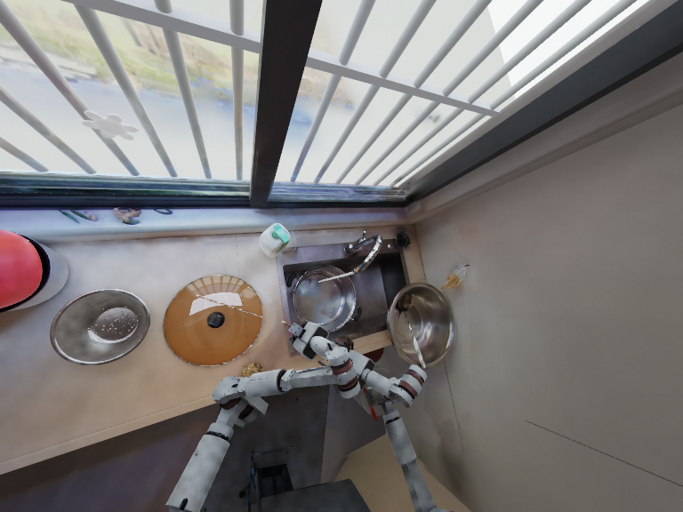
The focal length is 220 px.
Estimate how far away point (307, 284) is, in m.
1.16
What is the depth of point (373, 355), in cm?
172.4
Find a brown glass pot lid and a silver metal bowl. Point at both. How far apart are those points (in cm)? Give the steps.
Brown glass pot lid: pixel (199, 326), depth: about 74.7 cm
Silver metal bowl: pixel (100, 324), depth: about 68.3 cm
Gap across the image: about 26.3 cm
Depth gap = 74.7 - 68.3 = 6.4 cm
Total distance = sqrt(gap across the image^2 + depth gap^2) = sqrt(26.3^2 + 6.4^2) = 27.1 cm
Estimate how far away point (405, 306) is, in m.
1.13
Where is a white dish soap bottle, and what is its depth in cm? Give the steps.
Pixel: (277, 240)
Edges: (265, 230), (283, 249)
Apparent span = sqrt((283 - 265)^2 + (249 - 230)^2) = 26 px
True span: about 9.1 cm
Distance from the camera = focal length * true span / apparent span = 220 * 9.1 / 26 = 77.0 cm
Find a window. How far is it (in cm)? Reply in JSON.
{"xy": [286, 46], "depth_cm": 32.1}
